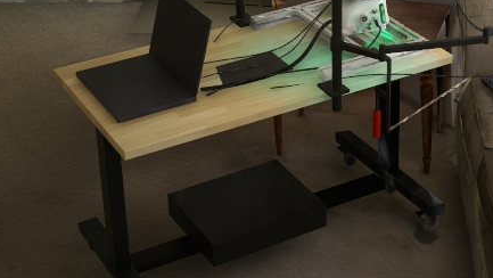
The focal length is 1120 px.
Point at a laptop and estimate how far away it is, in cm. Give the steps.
Pixel: (155, 81)
Edge pixels: (110, 114), (204, 14)
Span in pixels = √((204 − 110)² + (114 − 14)²) = 137 px
Physical span ≈ 41.1 cm
Depth = focal length × physical span / span in pixels = 1120 × 41.1 / 137 = 336.0 cm
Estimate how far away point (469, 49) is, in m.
4.22
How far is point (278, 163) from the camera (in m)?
4.11
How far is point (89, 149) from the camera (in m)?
4.59
